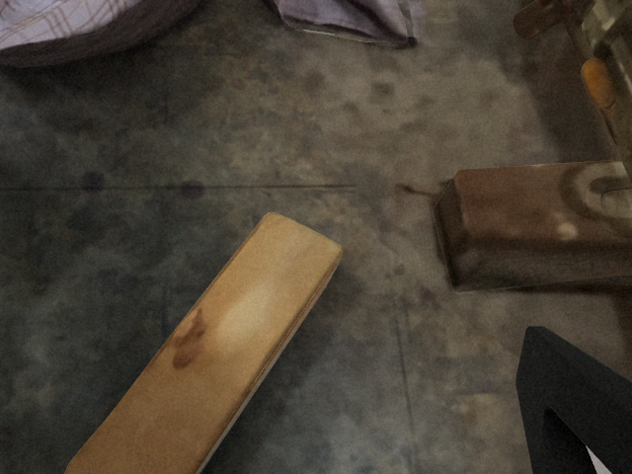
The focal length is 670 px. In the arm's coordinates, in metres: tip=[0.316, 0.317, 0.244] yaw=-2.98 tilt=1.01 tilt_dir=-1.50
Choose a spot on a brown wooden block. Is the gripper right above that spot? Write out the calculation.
Brown wooden block: pixel (500, 236)
Spot straight below the gripper: below the image
Error right in the image ~ 0.165 m
Error up in the image ~ 0.150 m
Image right, in the arm's axes = (cos(yaw), sin(yaw)) = (cos(-2.98), sin(-2.98)) = (-0.987, -0.161)
Image up, in the arm's axes = (-sin(yaw), cos(yaw)) = (0.161, -0.987)
Move = error right * image right + error up * image up = 0.165 * (-0.987, -0.161) + 0.150 * (0.161, -0.987) = (-0.139, -0.175) m
Target = tip + move = (0.316, 0.317) + (-0.139, -0.175) = (0.177, 0.142) m
Length of the move = sqrt((-0.139)**2 + (-0.175)**2) = 0.223 m
Lined up (within 0.02 m)? 0.223 >= 0.02, so no
